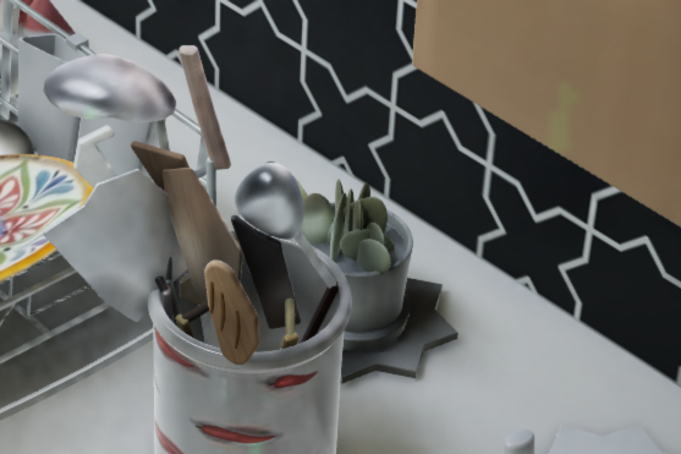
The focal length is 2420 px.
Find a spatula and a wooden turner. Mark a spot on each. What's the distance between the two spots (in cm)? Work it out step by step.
Spatula: at (135, 229), depth ≈ 167.6 cm
Wooden turner: at (202, 214), depth ≈ 164.2 cm
Difference across the image ≈ 4.8 cm
Depth difference = 167.6 - 164.2 = 3.4 cm
Straight-line distance = sqrt(difference across the image^2 + depth difference^2) = sqrt(4.8^2 + 3.4^2) = 5.9 cm
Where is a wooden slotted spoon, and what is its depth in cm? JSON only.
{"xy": [235, 306], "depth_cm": 160.5}
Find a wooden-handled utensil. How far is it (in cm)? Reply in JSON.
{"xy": [209, 125], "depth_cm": 169.1}
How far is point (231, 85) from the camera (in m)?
2.18
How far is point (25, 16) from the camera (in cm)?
217.6
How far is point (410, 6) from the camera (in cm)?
194.9
